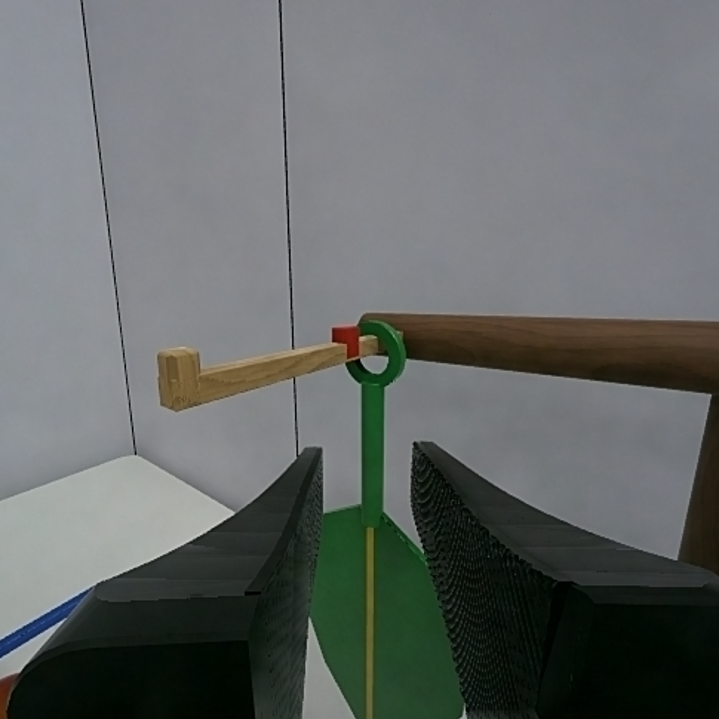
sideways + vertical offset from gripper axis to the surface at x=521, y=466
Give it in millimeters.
right by 118 millimeters, down by 67 millimeters
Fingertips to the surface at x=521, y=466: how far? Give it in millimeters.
~178 millimeters
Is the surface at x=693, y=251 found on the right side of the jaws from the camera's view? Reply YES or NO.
YES
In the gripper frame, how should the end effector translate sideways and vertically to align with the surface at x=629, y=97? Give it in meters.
right by 0.146 meters, up by 0.158 meters
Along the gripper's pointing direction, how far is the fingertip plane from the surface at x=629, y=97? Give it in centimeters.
~10.1 centimeters
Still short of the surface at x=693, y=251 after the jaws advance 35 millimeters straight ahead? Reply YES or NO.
YES
